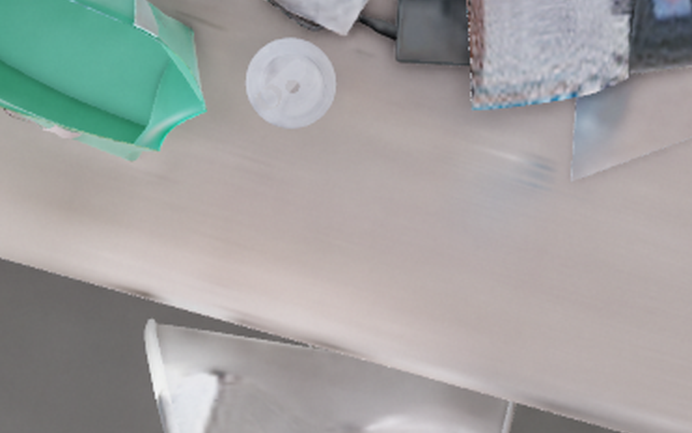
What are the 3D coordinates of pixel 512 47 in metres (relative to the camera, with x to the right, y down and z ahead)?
(0.193, -0.196, 1.340)

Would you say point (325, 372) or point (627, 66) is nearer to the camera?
point (627, 66)

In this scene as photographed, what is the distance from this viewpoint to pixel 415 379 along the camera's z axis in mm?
1618

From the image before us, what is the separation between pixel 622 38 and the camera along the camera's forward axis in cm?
137.6

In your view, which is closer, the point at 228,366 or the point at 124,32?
the point at 124,32

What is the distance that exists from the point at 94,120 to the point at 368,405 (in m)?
0.53

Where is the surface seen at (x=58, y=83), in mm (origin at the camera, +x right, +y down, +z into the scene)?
(-328, -153, 1341)

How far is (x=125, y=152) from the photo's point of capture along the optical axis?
1.18 metres

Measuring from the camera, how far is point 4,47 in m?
1.33

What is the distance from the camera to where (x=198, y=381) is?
1.46 meters

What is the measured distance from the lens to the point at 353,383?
5.215 ft

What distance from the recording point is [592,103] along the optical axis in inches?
55.14

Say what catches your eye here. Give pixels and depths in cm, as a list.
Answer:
- green tote bag (0, 17): 132.1 cm
- white chair (282, 430): 143.3 cm
- crinkled rectangular sheet (545, 51): 135.2 cm

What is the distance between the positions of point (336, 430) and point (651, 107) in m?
0.57

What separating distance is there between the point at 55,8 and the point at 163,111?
0.21m

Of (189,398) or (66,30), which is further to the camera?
(189,398)

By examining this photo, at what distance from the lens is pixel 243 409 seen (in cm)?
140.7

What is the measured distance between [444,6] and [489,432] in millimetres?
577
